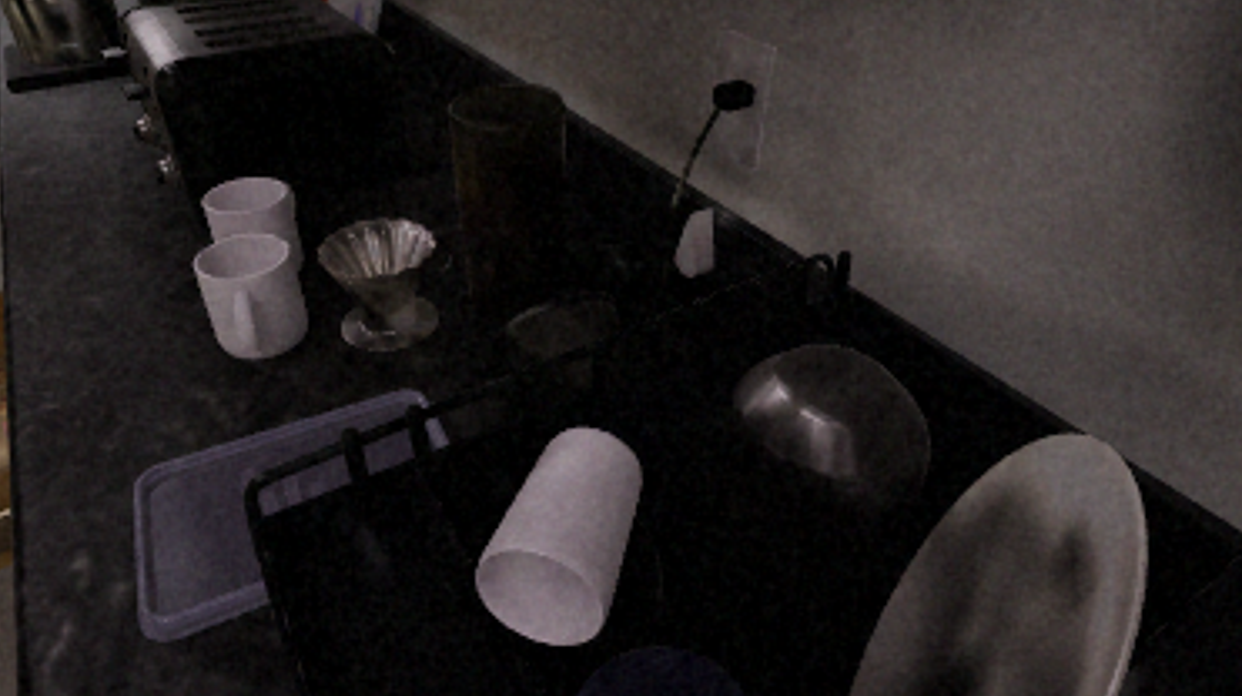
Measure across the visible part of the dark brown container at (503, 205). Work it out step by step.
Actual span ~ 9.4 cm
Edges: (459, 205), (565, 205)
Apparent span = 565 - 459 = 106 px
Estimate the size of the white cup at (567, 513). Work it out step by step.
Actual span ~ 9.1 cm
Edges: (528, 635), (596, 428)
Apparent span = sqrt((596 - 528)**2 + (635 - 428)**2) = 218 px
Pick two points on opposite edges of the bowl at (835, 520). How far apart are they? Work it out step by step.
Actual span ~ 16.8 cm
Edges: (781, 618), (845, 348)
Apparent span = sqrt((845 - 781)**2 + (618 - 348)**2) = 277 px
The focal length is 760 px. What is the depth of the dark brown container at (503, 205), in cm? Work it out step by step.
Distance = focal length * actual span / apparent span = 760 * 9.4 / 106 = 67.4 cm
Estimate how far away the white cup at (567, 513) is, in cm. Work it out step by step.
Distance = focal length * actual span / apparent span = 760 * 9.1 / 218 = 31.7 cm
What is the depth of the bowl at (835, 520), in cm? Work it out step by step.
Distance = focal length * actual span / apparent span = 760 * 16.8 / 277 = 46.1 cm
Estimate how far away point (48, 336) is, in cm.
70.4
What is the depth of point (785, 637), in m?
0.459
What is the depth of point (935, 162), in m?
0.535
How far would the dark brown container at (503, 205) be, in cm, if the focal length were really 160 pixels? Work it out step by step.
Distance = focal length * actual span / apparent span = 160 * 9.4 / 106 = 14.2 cm
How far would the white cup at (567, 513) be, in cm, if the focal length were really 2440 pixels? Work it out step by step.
Distance = focal length * actual span / apparent span = 2440 * 9.1 / 218 = 101.9 cm
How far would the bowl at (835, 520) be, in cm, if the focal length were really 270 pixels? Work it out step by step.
Distance = focal length * actual span / apparent span = 270 * 16.8 / 277 = 16.4 cm
